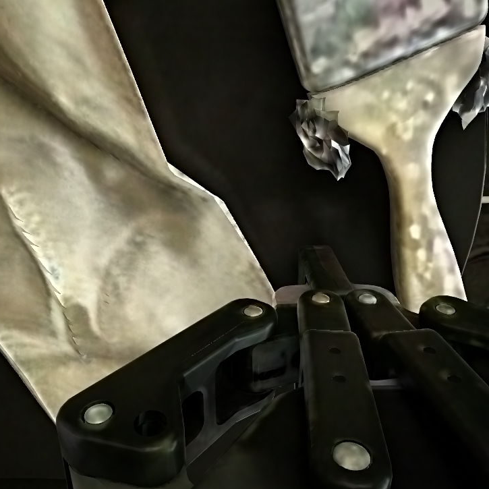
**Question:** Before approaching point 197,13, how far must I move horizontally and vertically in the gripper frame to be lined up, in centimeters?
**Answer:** Shift 3.9 centimeters to the left and 8.2 centimeters up.

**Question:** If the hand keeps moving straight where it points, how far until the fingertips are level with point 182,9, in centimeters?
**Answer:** I'd say 0.6 centimeters.

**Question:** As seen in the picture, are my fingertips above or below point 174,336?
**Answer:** In the picture, the fingertips are above point 174,336.

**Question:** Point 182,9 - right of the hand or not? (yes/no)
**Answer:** no

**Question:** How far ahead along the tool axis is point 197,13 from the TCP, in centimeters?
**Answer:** Close to 0.6 centimeters.

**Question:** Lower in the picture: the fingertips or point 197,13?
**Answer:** The fingertips are lower in the picture.

